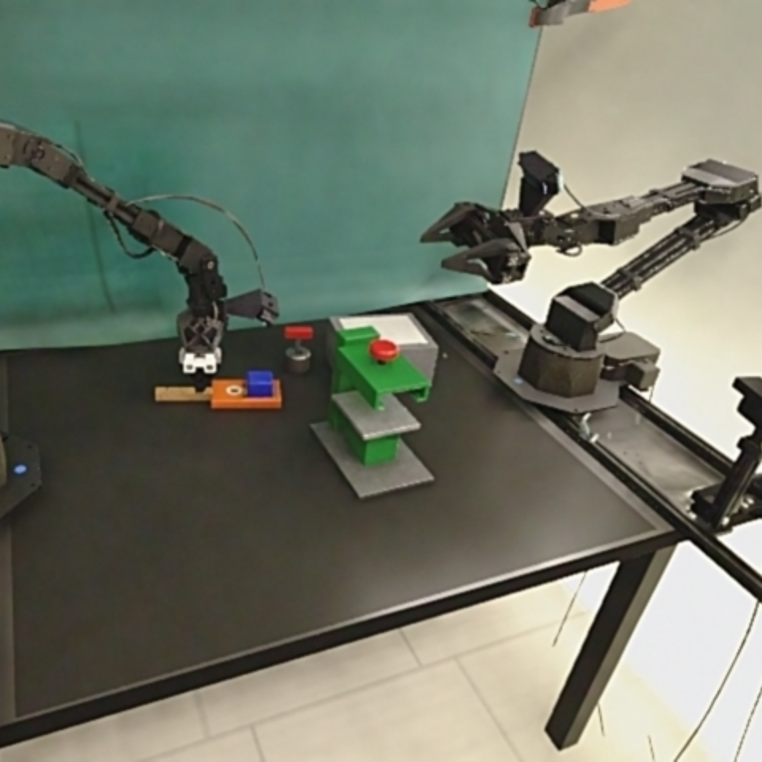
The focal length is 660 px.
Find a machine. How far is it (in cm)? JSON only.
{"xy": [359, 354], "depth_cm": 92.0}
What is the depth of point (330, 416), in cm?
102.1
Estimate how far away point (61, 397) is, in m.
1.058
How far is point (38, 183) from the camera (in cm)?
105.7
